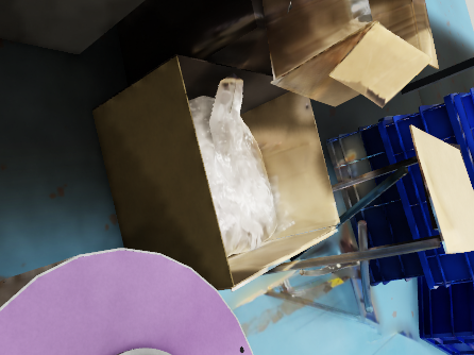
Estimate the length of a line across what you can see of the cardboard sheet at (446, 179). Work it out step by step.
Real size ~ 29.9 cm
Edges: (433, 137), (469, 250)
Size in the image = sqrt((469 - 433)**2 + (250 - 137)**2) = 119 px
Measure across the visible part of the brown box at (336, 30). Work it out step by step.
Real size ~ 35.5 cm
Edges: (266, 30), (431, 30)
Size in the image = 431 - 266 = 165 px
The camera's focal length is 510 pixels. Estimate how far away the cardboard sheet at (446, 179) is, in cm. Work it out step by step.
Distance from the camera = focal length * real size / size in the image = 510 * 29.9 / 119 = 128.1 cm
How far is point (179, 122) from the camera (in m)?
1.00
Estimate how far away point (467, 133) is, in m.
1.54
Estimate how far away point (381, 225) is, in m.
1.88
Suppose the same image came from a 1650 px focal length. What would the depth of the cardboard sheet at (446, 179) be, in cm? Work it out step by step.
Distance from the camera = focal length * real size / size in the image = 1650 * 29.9 / 119 = 414.6 cm
